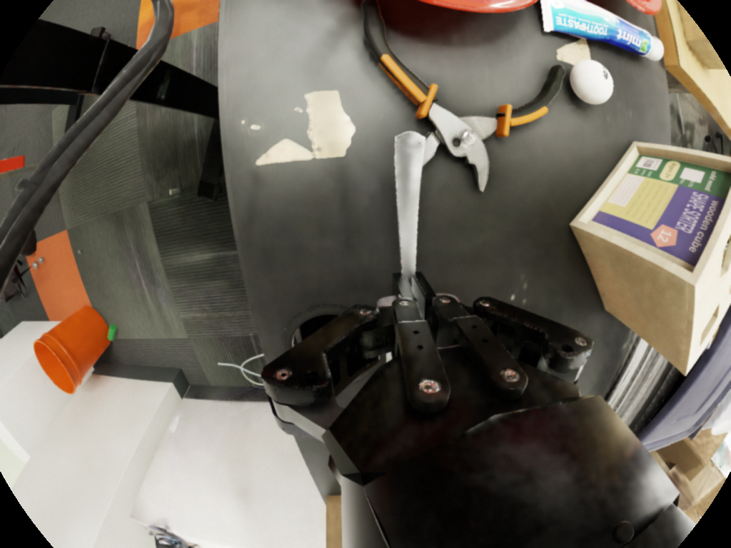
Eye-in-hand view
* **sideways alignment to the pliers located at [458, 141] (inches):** right by 1.7
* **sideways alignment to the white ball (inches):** right by 5.9
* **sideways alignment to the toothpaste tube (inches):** right by 5.5
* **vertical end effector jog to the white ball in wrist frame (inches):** up by 6.1
